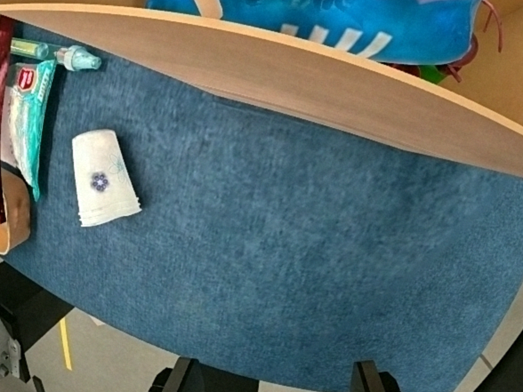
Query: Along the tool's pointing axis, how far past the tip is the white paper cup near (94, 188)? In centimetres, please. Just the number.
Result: 16.4
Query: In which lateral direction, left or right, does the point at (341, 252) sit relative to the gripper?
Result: right
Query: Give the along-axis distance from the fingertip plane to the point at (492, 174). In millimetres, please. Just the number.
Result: 225
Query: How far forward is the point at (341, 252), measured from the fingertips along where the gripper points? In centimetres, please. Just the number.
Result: 22.6
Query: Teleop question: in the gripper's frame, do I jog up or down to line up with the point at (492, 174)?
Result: up
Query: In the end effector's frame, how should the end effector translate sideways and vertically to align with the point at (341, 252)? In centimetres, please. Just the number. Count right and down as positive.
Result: [+6.2, +4.0]
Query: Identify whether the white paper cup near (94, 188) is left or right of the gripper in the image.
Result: left
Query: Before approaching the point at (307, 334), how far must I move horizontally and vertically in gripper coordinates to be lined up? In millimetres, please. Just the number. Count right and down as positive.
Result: [+27, +157]
